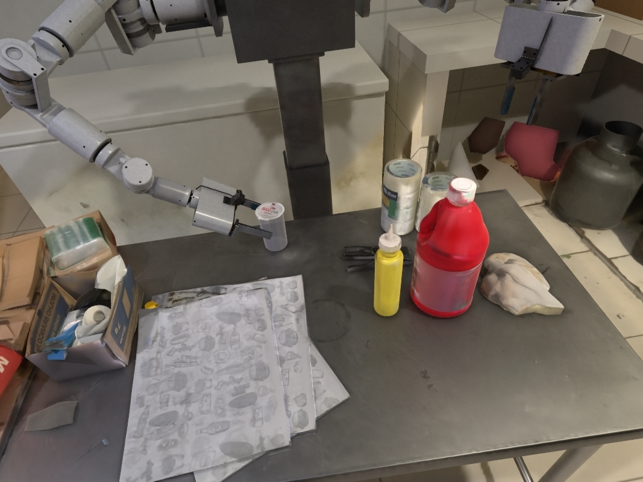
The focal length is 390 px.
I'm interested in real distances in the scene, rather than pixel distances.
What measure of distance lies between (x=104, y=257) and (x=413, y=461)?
79.4 centimetres

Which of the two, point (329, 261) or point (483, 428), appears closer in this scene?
point (483, 428)

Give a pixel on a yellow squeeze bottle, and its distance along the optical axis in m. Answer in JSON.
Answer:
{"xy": [385, 272], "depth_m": 0.770}

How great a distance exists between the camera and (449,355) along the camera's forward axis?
2.589 feet

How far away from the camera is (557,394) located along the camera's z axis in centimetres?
71.8

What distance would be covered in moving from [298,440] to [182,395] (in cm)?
24.5

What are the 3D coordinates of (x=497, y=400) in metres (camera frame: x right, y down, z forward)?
(0.317, 0.288, 0.716)

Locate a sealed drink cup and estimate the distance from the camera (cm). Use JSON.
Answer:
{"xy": [273, 220], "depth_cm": 97.6}

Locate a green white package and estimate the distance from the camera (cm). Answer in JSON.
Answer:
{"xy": [64, 248], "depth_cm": 90.3}

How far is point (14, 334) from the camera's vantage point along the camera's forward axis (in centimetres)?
81.1

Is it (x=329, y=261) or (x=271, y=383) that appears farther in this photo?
(x=329, y=261)

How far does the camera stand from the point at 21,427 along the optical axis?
0.736 m

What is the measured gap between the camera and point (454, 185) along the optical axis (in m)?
0.695

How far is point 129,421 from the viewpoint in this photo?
72.5 centimetres

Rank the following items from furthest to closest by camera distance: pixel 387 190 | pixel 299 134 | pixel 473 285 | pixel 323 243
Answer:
pixel 299 134 → pixel 323 243 → pixel 387 190 → pixel 473 285

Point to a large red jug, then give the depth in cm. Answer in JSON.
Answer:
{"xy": [451, 278], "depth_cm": 76.4}

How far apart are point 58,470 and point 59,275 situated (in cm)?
41.6

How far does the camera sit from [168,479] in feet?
2.142

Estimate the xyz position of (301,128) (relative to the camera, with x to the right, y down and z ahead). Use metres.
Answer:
(-0.061, -0.330, 1.152)

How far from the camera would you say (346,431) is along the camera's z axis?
2.274ft

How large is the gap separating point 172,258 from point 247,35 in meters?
0.599
